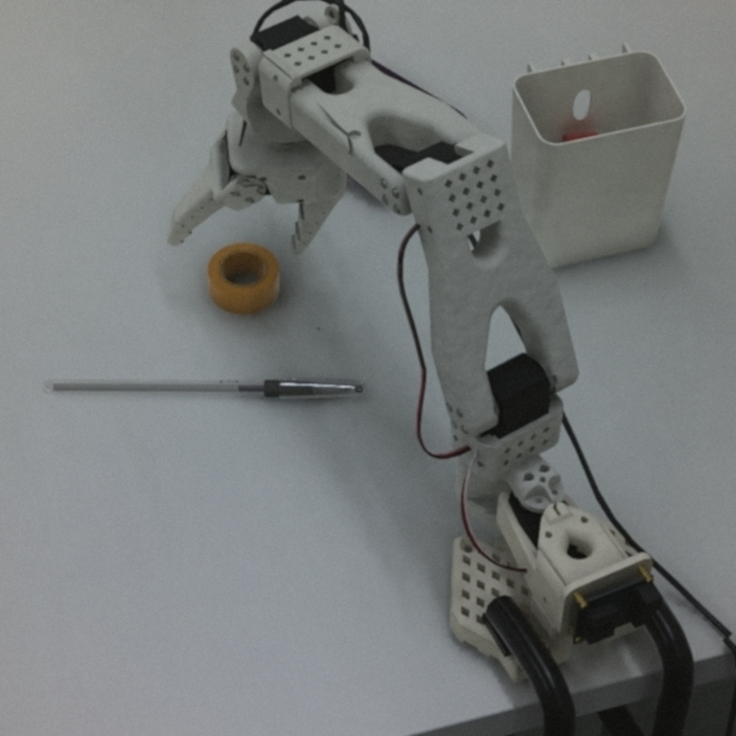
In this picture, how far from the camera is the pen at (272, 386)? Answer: 1.40 meters
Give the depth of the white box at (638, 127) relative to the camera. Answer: 1.40 meters
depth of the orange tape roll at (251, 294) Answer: 1.43 meters
